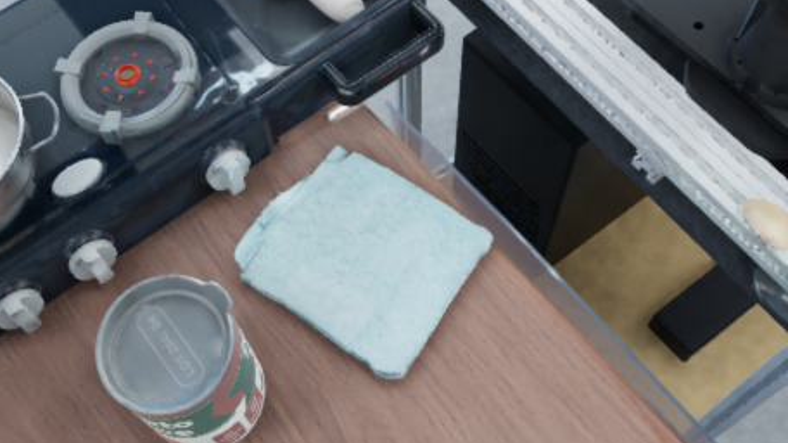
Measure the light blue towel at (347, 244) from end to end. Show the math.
Physical size ≈ 12.3 cm
Endpoints: (276, 197), (445, 311)
Size in pixels = sqrt((445 - 276)^2 + (311 - 197)^2) = 204 px
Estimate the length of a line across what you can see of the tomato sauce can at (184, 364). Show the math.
Physical size ≈ 6.6 cm
Endpoints: (113, 396), (245, 337)
Size in pixels = sqrt((245 - 113)^2 + (396 - 337)^2) = 145 px
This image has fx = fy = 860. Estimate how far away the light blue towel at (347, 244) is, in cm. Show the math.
Depth = focal length * physical size / size in pixels = 860 * 12.3 / 204 = 51.9 cm
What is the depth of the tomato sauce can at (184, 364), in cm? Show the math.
Depth = focal length * physical size / size in pixels = 860 * 6.6 / 145 = 39.1 cm
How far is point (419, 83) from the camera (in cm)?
89.5
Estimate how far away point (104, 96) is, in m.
0.497
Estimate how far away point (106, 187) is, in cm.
47.8
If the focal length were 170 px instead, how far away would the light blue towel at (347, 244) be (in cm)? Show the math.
Depth = focal length * physical size / size in pixels = 170 * 12.3 / 204 = 10.2 cm
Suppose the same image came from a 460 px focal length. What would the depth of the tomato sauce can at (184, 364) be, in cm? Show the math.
Depth = focal length * physical size / size in pixels = 460 * 6.6 / 145 = 20.9 cm
